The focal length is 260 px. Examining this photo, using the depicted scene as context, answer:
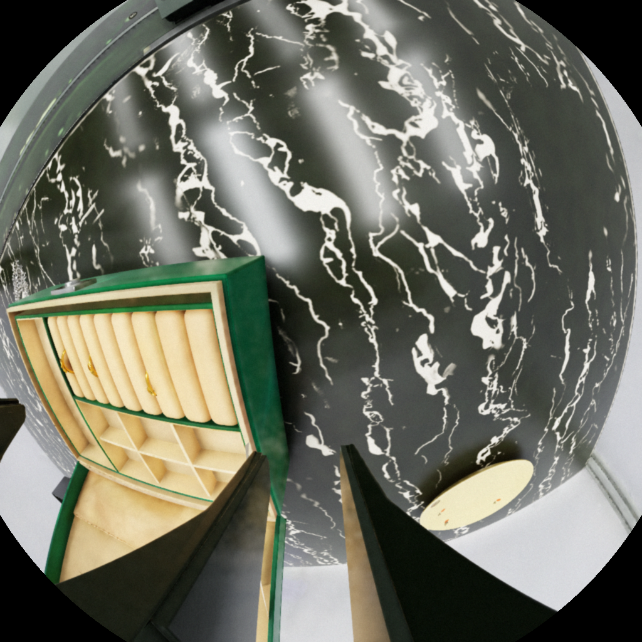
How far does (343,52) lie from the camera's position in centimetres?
9.5

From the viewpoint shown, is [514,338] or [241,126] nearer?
[241,126]

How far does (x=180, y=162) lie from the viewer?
4.83 inches

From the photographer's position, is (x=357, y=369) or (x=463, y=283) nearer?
(x=463, y=283)

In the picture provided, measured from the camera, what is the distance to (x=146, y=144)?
4.58 inches

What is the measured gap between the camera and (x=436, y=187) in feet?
0.411

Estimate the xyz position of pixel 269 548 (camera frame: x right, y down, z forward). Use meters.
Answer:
(-0.038, 0.169, 0.137)

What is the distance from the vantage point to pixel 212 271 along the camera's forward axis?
0.098 m

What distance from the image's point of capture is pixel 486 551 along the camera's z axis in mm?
258

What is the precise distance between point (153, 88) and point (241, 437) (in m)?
0.235

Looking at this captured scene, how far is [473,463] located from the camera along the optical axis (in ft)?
0.681

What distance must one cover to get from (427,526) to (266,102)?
435 millimetres

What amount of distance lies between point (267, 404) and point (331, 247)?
9.7cm

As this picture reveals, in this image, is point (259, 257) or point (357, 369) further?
point (357, 369)

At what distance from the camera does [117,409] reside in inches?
4.74

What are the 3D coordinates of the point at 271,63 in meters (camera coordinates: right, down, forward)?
(-0.030, -0.156, 0.099)

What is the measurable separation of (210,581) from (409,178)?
170 millimetres
